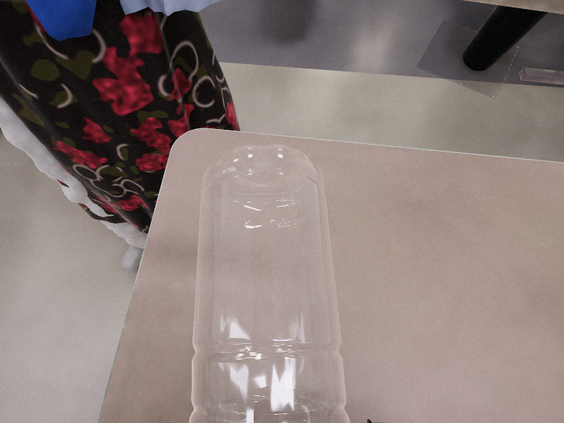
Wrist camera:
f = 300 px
distance the surface at (541,178) and the surface at (513,140)
(in meters) -> About 1.43 m.
Range to the surface at (410,248), in meters? -> Roughly 0.21 m from the viewpoint.
How far is the surface at (104,332) from me, looking through this camera, in meters? -> Somewhere near 0.91 m.
Which is the more faraway one, the surface at (465,48) or the surface at (541,178)? -> The surface at (465,48) is further away.
Checking: how far is the surface at (259,92) from my camera right now, in meters? -> 1.43 m.
